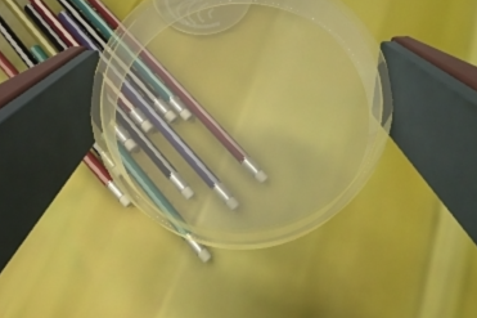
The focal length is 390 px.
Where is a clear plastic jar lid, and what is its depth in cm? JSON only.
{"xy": [298, 83], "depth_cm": 9.1}
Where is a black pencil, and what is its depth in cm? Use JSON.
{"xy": [9, 37], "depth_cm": 26.4}
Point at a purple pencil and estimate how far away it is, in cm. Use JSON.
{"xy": [75, 31], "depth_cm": 26.5}
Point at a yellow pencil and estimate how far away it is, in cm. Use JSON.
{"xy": [43, 43], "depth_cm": 26.1}
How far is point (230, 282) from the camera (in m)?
0.212
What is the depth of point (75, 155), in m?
0.082
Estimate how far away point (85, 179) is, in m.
0.235
